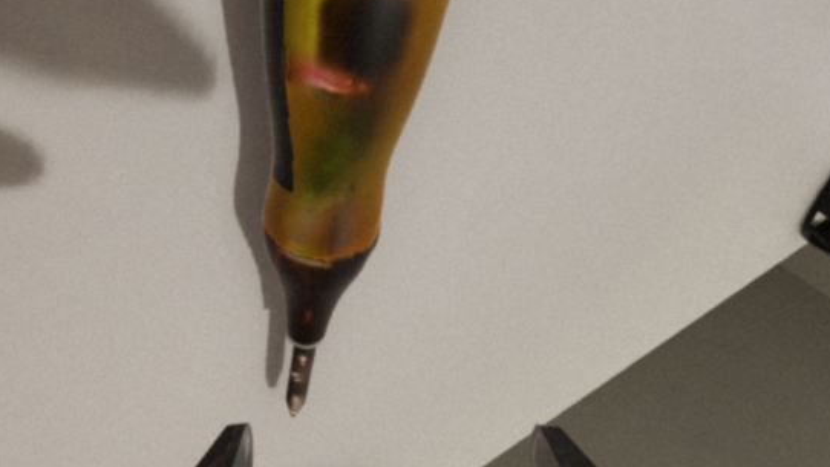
Which vertical adjustment, up or down in the camera picture, aims the jaws straight at the surface at [371, 127]?
Shift up, then it points at the surface at [371, 127].
left or right to line up w/ the surface at [297, 140]?
Looks like left.
Is the surface at [371, 127] beyond where the jaws end up after a 1 inch advance along their pointing direction? Return a boolean.
true
how much to move the arm left or right and up or down so it lines up with the surface at [415, 6]
A rough figure will do.
About 0 inches to the right and 2 inches up.
